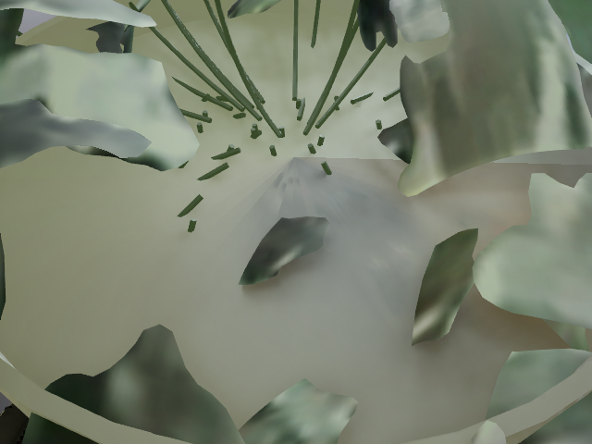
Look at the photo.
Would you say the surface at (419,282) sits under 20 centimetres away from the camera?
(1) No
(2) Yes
2
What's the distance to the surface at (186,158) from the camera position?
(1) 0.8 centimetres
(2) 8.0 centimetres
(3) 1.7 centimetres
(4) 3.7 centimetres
2
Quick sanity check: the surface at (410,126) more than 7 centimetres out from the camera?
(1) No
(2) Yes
2
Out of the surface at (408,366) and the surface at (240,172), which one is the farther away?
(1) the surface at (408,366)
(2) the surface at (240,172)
2
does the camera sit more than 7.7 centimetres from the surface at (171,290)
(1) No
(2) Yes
2
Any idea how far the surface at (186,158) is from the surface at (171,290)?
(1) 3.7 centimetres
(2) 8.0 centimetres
1
